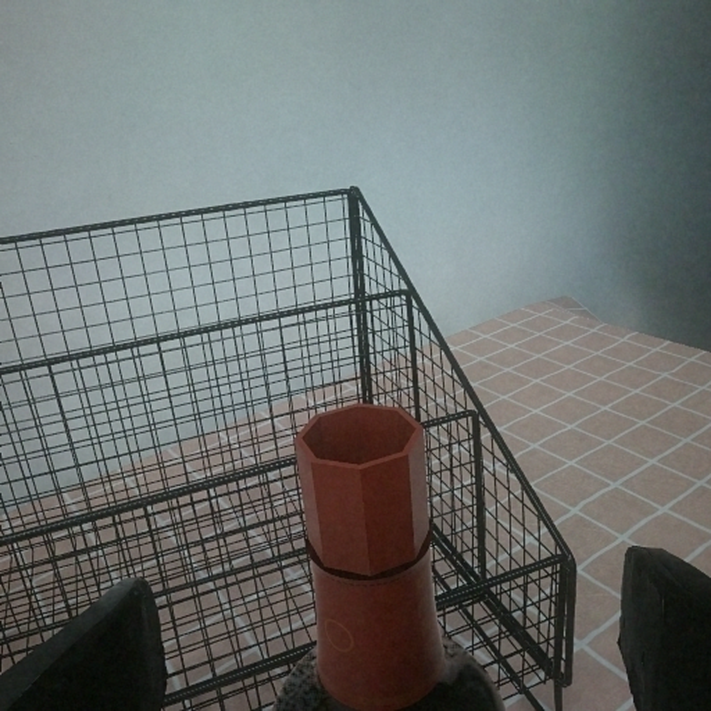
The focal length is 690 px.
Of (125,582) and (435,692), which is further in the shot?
(435,692)

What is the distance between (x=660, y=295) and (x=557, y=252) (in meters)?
0.279

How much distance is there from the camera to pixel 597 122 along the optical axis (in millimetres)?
848

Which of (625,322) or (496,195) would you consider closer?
(496,195)

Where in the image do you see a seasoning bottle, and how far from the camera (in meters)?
(395, 658), 0.143 meters

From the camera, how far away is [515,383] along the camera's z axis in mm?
672

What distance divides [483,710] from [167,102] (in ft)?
1.622

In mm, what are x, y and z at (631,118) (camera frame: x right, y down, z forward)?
(354, -304, 886)

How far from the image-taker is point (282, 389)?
672 millimetres

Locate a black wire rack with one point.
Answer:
(571, 571)

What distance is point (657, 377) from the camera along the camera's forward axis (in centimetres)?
65.9

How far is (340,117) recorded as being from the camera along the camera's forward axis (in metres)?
0.627

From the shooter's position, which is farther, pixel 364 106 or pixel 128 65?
pixel 364 106

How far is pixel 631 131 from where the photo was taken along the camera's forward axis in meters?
0.893

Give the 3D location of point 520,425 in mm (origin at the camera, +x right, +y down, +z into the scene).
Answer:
(143, 61, 598)

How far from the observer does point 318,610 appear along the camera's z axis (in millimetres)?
148

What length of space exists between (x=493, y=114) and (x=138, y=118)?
0.389 metres

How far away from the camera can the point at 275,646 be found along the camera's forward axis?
1.305 ft
